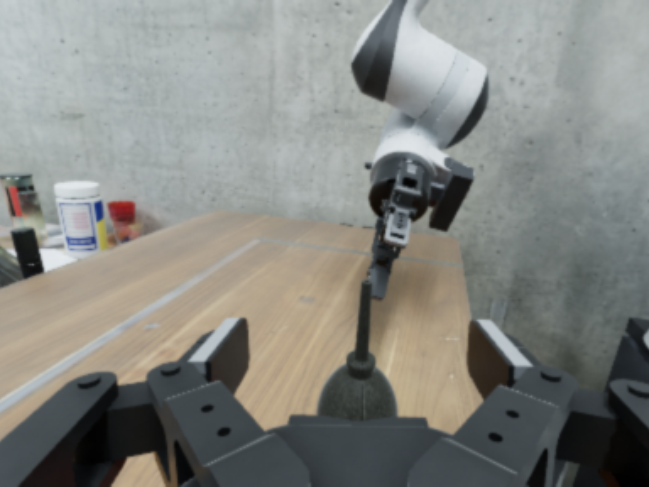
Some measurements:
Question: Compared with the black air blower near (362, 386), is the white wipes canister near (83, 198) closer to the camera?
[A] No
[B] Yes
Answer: A

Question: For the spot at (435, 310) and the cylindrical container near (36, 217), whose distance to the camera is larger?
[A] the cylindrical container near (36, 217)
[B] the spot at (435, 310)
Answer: A

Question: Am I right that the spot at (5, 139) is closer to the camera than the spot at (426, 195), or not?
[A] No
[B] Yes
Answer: A

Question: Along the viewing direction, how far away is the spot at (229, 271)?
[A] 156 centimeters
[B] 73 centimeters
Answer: B

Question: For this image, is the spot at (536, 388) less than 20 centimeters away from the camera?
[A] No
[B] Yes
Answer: B

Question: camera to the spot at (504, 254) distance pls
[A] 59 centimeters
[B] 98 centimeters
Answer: B

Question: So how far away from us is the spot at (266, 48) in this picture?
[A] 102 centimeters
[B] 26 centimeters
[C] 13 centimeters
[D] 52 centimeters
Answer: A

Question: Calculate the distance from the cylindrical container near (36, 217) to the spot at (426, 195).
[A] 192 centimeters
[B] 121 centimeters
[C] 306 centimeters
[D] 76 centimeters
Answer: B

